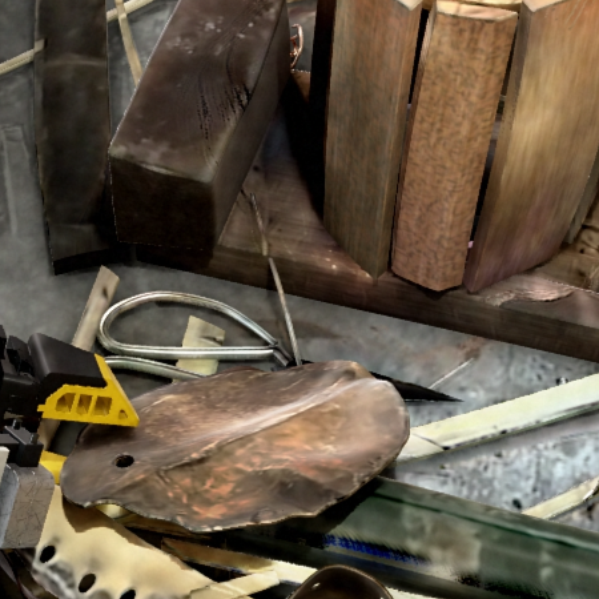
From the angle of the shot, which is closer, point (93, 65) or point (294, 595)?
point (294, 595)

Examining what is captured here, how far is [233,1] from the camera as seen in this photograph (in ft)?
5.277

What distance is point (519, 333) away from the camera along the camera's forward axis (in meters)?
1.556

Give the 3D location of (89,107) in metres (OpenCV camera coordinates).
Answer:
(-0.127, -0.117, 1.675)

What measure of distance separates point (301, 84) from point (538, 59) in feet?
0.906

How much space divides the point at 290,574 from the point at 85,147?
0.351m

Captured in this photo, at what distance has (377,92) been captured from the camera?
1447 millimetres

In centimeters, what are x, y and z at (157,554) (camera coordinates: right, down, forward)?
(-7.3, 13.1, 141.9)

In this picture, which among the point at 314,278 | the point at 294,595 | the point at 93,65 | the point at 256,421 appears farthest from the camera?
the point at 93,65

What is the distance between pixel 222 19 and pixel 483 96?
22.9 centimetres

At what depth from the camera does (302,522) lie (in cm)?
142.1

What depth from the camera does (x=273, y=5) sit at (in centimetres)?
160.6

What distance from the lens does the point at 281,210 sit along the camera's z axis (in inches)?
62.64

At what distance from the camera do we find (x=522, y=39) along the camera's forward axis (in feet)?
4.596

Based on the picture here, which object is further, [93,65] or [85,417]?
[93,65]

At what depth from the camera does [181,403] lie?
59.30 inches

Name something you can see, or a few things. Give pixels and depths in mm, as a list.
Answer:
- dark wooden slat (68, 21): 1718 mm
- thin brown sheet (187, 430): 1476 mm

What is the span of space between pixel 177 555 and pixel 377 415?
0.432ft
